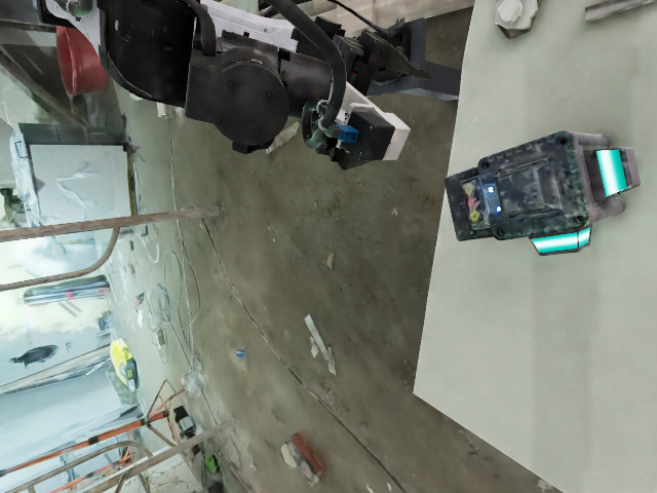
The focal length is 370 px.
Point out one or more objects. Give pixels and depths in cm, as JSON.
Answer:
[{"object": "light grey chip", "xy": [532, 10], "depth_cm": 36.7}, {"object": "dark grey boxy machine", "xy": [552, 184], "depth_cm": 28.7}, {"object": "long pale strip", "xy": [320, 342], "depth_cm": 138.2}, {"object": "brick", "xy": [299, 454], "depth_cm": 157.1}]

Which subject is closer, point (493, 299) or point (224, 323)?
point (493, 299)

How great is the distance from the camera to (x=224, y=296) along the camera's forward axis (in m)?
1.97

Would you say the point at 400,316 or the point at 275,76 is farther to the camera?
the point at 400,316

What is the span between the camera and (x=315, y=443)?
1538 millimetres

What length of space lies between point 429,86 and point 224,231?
134.7 centimetres

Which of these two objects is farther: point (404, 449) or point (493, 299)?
point (404, 449)

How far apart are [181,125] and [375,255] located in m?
1.46

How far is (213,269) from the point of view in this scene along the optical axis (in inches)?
79.32

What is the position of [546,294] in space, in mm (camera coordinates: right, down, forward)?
(243, 53, 412)

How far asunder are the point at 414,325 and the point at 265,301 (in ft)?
2.62

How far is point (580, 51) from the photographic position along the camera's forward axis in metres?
0.35

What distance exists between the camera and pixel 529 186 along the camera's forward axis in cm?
28.5

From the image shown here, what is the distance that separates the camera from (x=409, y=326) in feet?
3.47

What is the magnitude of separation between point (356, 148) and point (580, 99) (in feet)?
0.79

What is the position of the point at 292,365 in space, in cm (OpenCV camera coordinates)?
(-15.5, 50.4, 157.1)

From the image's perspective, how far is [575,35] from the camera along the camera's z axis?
355 millimetres

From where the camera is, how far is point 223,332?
205.7 centimetres
